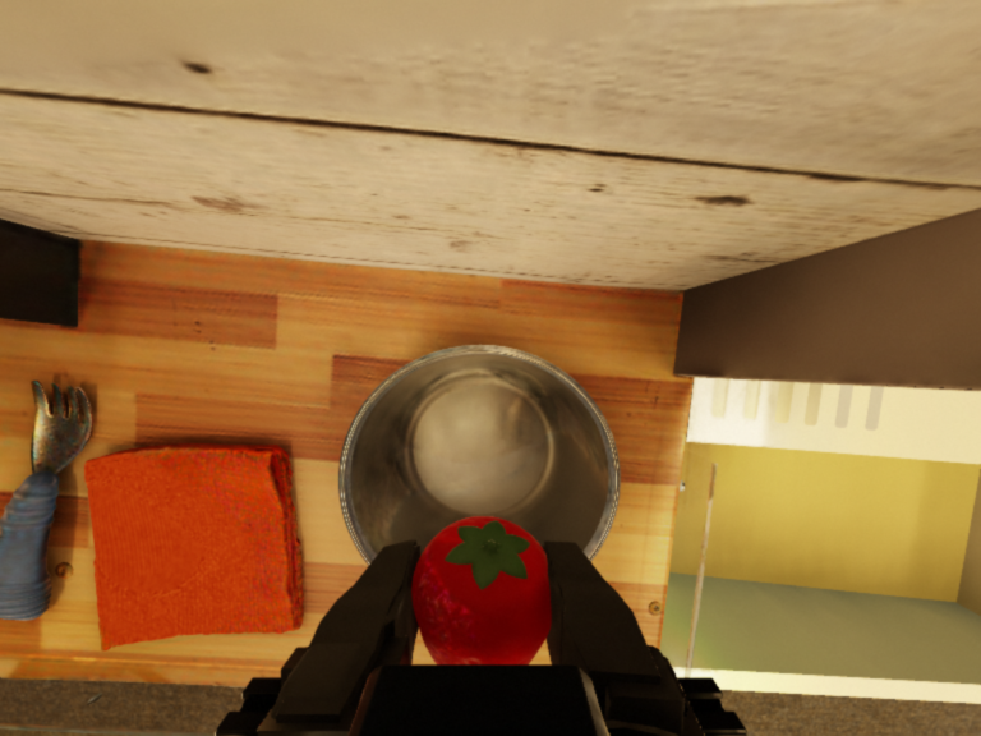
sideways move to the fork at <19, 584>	9 inches left
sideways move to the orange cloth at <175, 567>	7 inches left
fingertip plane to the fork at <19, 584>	2 inches
